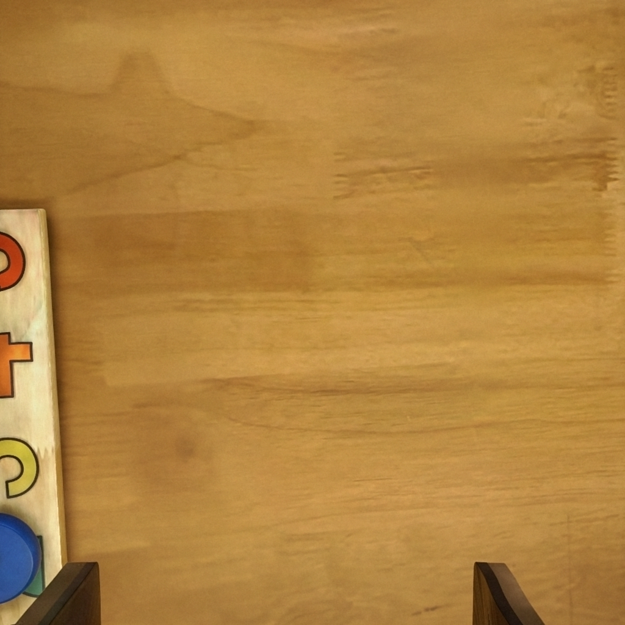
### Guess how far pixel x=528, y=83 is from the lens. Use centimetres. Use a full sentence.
Relative to the camera, pixel x=528, y=83 sits at a depth of 33.5 cm.

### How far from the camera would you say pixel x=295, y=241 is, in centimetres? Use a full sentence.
Pixel x=295, y=241 lies at roughly 33.1 cm from the camera.

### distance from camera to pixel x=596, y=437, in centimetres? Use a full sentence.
The depth of pixel x=596, y=437 is 35.0 cm.

